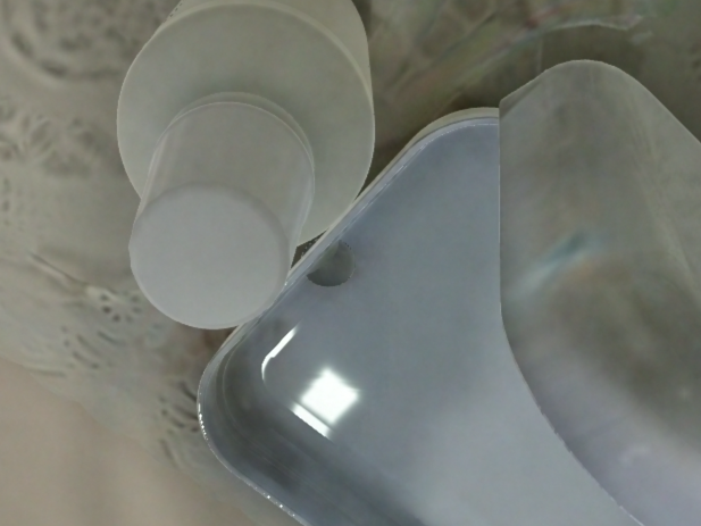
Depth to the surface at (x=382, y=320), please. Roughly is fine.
About 27 centimeters
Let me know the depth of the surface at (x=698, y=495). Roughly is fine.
About 12 centimeters
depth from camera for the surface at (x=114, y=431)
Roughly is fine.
About 29 centimeters
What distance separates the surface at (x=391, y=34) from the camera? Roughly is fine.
About 24 centimeters
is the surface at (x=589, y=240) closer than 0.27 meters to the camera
Yep
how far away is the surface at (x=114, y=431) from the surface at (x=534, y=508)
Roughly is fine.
About 12 centimeters
